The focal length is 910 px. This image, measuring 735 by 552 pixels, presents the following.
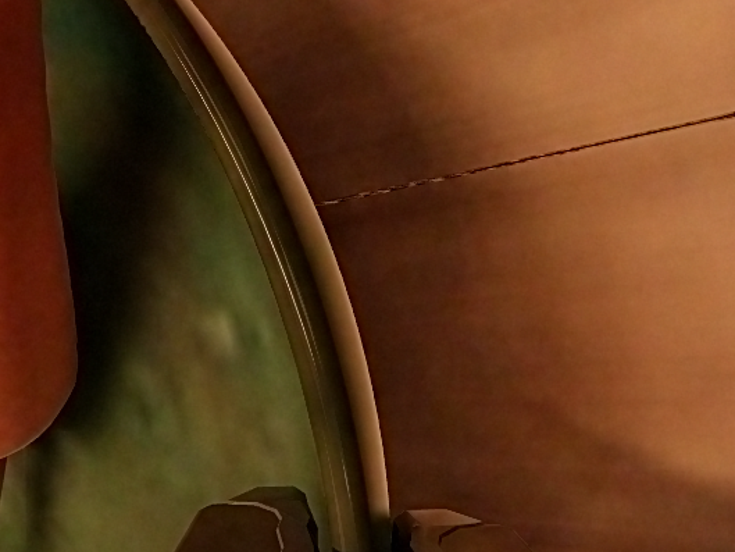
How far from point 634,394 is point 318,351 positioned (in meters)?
0.074

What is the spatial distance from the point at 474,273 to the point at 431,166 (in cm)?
2.1

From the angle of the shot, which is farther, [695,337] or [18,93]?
[695,337]

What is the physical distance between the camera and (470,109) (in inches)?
6.19

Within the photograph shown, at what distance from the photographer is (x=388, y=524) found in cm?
10.7

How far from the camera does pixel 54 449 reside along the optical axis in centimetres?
19.3

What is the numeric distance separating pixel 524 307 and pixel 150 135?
70mm

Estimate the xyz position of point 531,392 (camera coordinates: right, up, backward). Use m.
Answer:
(0.029, -0.021, -0.161)

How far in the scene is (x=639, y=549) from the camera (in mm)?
154

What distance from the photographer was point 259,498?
111 millimetres

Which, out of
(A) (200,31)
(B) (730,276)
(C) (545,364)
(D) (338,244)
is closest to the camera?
(A) (200,31)

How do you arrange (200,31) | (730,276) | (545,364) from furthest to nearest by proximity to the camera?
(545,364) > (730,276) > (200,31)

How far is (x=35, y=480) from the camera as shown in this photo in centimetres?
20.1

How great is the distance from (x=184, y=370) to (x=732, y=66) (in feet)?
0.328

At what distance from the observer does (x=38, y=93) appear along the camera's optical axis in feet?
0.389

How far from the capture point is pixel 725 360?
139 millimetres

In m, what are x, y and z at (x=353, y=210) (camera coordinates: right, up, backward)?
(-0.003, 0.013, -0.177)

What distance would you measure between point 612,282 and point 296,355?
2.79 inches

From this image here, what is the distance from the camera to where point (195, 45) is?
3.84 inches

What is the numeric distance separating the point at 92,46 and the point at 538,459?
0.342ft

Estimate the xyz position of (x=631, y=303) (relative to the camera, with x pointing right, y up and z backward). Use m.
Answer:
(0.042, -0.004, -0.147)

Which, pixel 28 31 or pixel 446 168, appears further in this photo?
pixel 446 168

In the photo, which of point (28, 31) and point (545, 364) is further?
point (545, 364)
